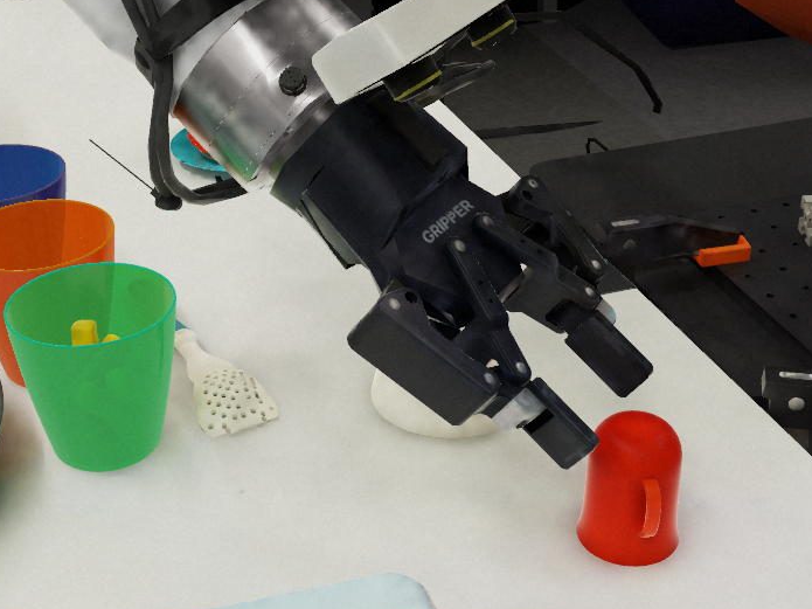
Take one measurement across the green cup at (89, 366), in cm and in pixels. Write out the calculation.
Physical size ≈ 10.0 cm
Opposite edges: (89, 263), (89, 472)
Size in pixels = 472 - 263 = 209 px
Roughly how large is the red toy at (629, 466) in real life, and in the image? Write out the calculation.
Physical size ≈ 6.7 cm
Opposite edges: (626, 565), (632, 410)
Size in pixels = √((632 - 626)² + (565 - 410)²) = 155 px
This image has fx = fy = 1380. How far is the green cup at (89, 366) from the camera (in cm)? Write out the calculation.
Distance from the camera = focal length × physical size / size in pixels = 1380 × 10.0 / 209 = 66.0 cm
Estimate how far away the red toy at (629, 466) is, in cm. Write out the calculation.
Distance from the camera = focal length × physical size / size in pixels = 1380 × 6.7 / 155 = 59.7 cm
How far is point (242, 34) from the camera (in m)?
0.559
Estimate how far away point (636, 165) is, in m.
1.028
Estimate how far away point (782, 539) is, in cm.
61.0
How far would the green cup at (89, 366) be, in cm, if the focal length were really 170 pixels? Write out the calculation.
Distance from the camera = focal length × physical size / size in pixels = 170 × 10.0 / 209 = 8.1 cm
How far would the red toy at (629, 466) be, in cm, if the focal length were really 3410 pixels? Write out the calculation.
Distance from the camera = focal length × physical size / size in pixels = 3410 × 6.7 / 155 = 147.4 cm
